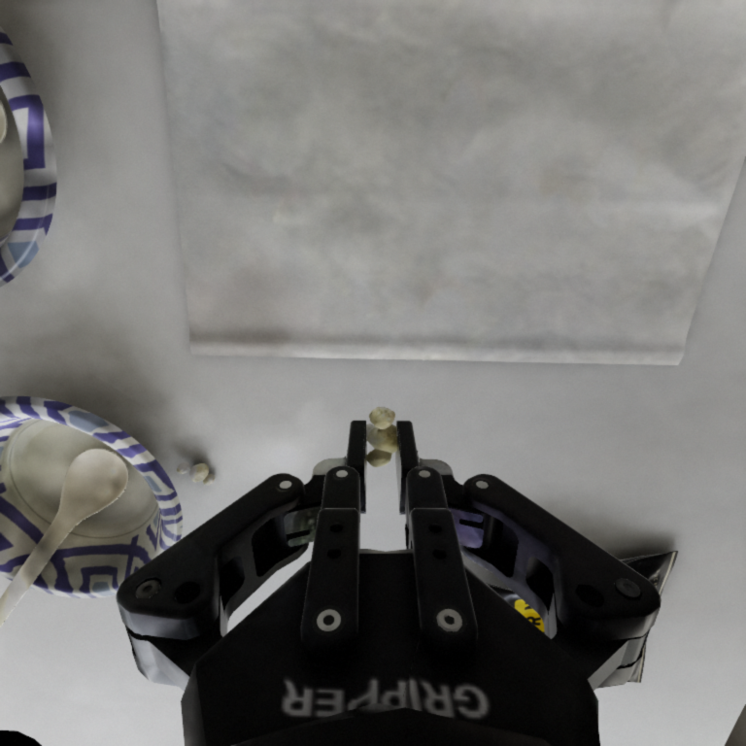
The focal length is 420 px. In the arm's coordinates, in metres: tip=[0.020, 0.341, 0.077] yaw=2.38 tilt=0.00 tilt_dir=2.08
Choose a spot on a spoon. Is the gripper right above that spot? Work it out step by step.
Spoon: at (83, 488)
Going straight down, the gripper lands at: (378, 372)
Error right in the picture ≈ -0.196 m
Error up in the picture ≈ -0.079 m
Picture right, in the arm's axes = (cos(yaw), sin(yaw)) = (cos(2.38), sin(2.38)) = (-0.724, 0.690)
Picture up, in the arm's axes = (-sin(yaw), cos(yaw)) = (-0.690, -0.724)
Move = error right * picture right + error up * picture up = -0.196 * (-0.724, 0.690) + (-0.079) * (-0.690, -0.724) = (0.196, -0.078) m
New position = tip + move = (0.020, 0.341) + (0.196, -0.078) = (0.216, 0.263) m
Distance to move = sqrt(0.196^2 + (-0.078)^2) = 0.211 m
Lined up (within 0.02 m)? 0.211 >= 0.02, so no
